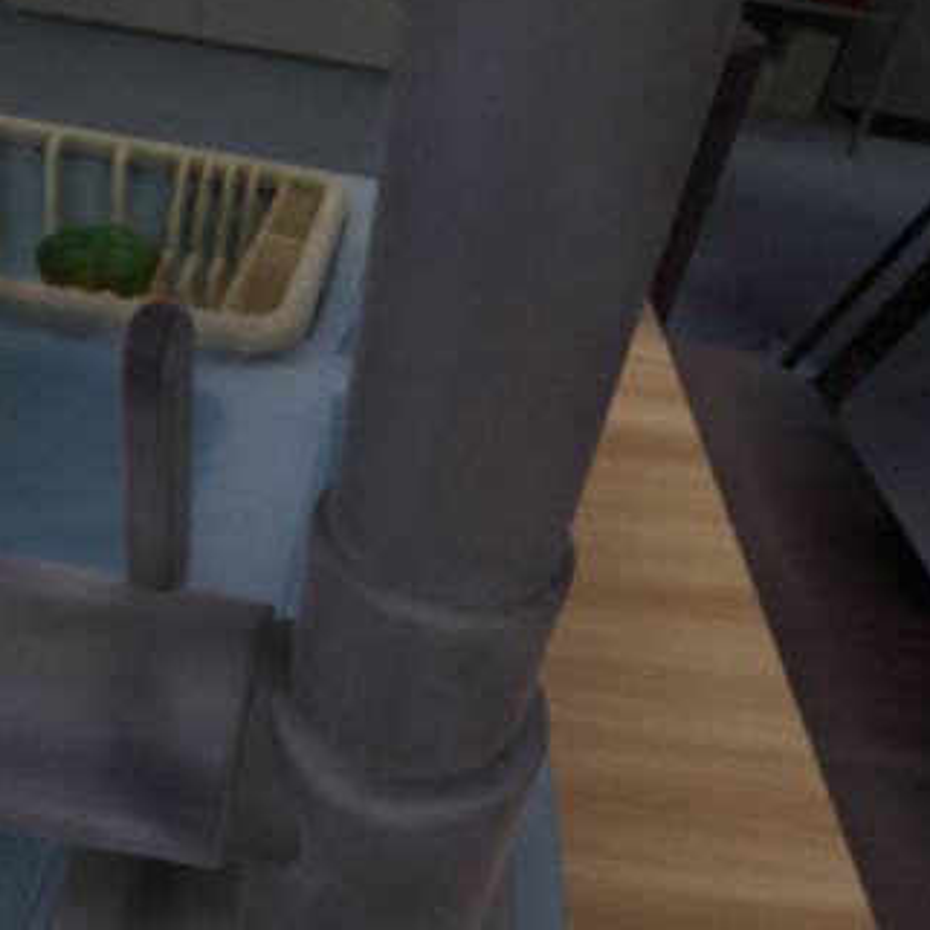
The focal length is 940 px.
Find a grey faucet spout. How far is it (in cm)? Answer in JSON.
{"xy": [563, 192], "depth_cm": 5.2}
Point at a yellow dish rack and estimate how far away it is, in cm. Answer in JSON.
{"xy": [308, 204], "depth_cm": 33.7}
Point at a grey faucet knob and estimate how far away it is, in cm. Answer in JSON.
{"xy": [42, 708], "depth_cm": 8.1}
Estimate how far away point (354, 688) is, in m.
0.074
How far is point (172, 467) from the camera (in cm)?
8.3
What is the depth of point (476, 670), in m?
0.071
